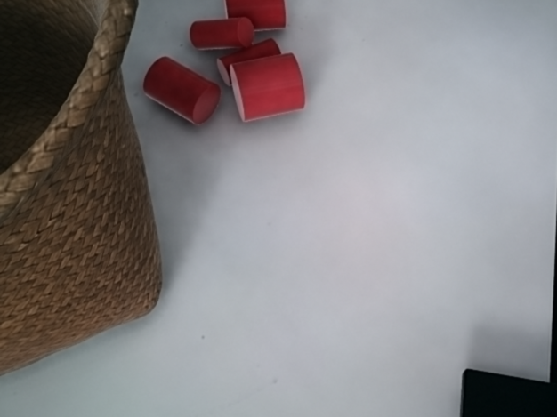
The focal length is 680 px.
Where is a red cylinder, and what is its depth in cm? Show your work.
Pixel: (245, 2)
Edges: (226, 11), (284, 7)
Span in the image = sqrt((284 - 226)^2 + (11 - 7)^2) = 58 px
Real span ≈ 4.9 cm
Depth = focal length * real span / span in the image = 680 * 4.9 / 58 = 57.4 cm
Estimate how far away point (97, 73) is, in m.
0.259
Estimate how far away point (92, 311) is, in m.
0.382
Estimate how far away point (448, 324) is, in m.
0.476
